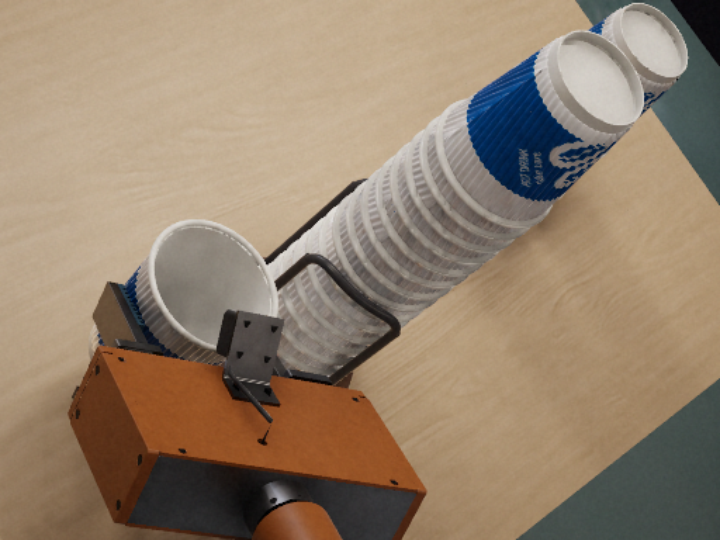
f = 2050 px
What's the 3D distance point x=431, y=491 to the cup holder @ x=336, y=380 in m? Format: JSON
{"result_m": 0.12}
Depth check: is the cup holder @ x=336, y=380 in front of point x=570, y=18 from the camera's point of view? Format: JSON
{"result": true}
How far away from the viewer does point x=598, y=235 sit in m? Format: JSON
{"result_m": 1.49}
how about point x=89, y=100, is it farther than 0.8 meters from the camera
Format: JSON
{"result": true}
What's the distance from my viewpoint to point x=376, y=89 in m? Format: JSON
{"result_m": 1.43}
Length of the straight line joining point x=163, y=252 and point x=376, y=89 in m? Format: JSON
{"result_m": 0.36}
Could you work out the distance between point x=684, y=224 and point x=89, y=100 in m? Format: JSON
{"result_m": 0.50}
